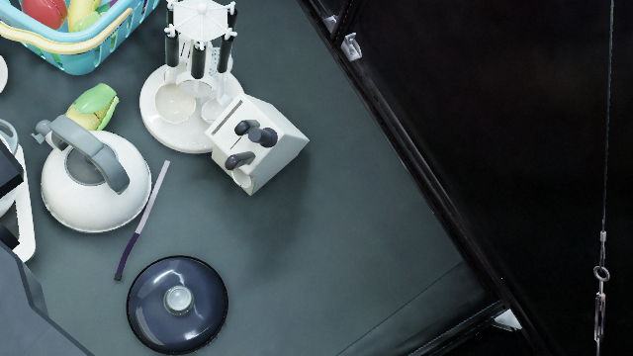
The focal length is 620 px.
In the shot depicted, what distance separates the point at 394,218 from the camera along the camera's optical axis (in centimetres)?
83.0

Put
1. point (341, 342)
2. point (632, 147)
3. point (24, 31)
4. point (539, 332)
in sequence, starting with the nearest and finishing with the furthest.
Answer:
point (632, 147)
point (24, 31)
point (341, 342)
point (539, 332)

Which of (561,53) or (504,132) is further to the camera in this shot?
(504,132)

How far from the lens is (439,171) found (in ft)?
2.769

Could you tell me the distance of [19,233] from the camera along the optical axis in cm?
68.4

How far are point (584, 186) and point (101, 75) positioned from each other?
60.7 centimetres

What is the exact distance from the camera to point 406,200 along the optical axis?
84.4cm

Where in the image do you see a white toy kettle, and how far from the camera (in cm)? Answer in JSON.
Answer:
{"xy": [62, 191], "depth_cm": 68.9}

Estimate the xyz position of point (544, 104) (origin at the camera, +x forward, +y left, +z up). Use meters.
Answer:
(0.624, -0.231, 0.075)

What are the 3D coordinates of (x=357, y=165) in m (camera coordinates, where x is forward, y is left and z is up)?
(0.850, -0.056, 0.017)

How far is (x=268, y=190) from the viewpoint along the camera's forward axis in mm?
806

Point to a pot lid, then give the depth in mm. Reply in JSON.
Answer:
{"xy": [171, 289], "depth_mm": 703}

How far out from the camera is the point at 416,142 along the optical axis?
86.6 cm

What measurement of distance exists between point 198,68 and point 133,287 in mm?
264

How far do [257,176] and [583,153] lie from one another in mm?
358

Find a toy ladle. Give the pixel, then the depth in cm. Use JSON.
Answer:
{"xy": [169, 98], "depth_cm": 78.2}

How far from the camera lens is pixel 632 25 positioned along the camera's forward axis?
507 mm

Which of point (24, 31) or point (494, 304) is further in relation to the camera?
point (494, 304)

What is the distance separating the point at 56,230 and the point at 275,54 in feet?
1.253

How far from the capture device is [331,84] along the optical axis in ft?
2.932
